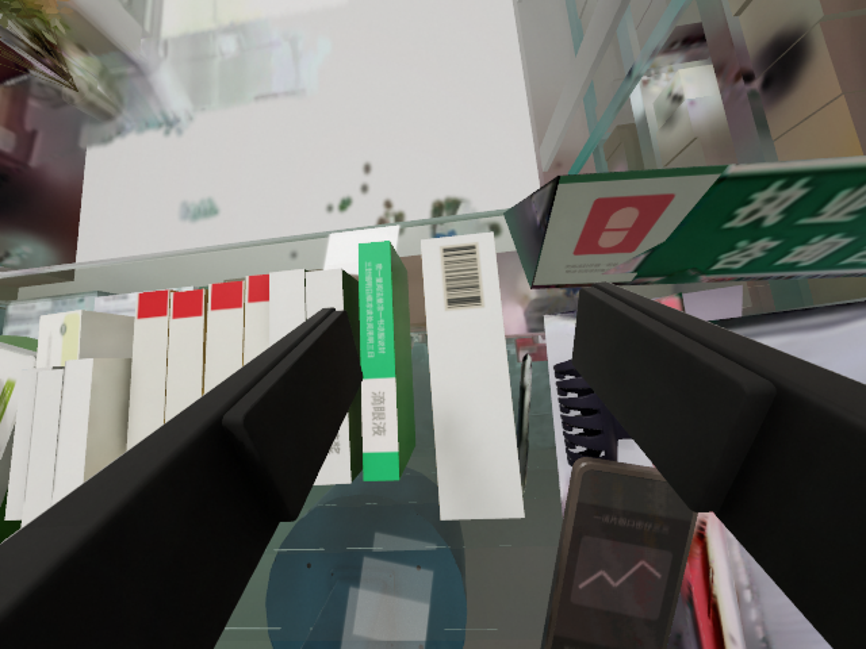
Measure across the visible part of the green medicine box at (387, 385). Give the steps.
Actual size ≈ 14.7 cm
Edges: (384, 240), (389, 479)
Size in pixels = √((389 − 384)² + (479 − 240)²) = 239 px
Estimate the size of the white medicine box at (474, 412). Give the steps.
Actual size ≈ 13.1 cm
Edges: (462, 235), (482, 518)
Size in pixels = √((482 − 462)² + (518 − 235)²) = 284 px
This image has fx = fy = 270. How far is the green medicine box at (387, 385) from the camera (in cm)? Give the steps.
Depth = focal length × actual size ÷ size in pixels = 270 × 14.7 ÷ 239 = 16.6 cm
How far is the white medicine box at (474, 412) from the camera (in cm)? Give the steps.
Depth = focal length × actual size ÷ size in pixels = 270 × 13.1 ÷ 284 = 12.5 cm
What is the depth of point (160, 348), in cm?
18.3
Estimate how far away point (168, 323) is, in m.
0.185
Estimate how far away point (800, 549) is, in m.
0.029
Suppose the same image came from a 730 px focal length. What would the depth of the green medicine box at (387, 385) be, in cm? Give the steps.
Depth = focal length × actual size ÷ size in pixels = 730 × 14.7 ÷ 239 = 44.9 cm
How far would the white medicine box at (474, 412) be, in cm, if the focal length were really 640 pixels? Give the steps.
Depth = focal length × actual size ÷ size in pixels = 640 × 13.1 ÷ 284 = 29.5 cm
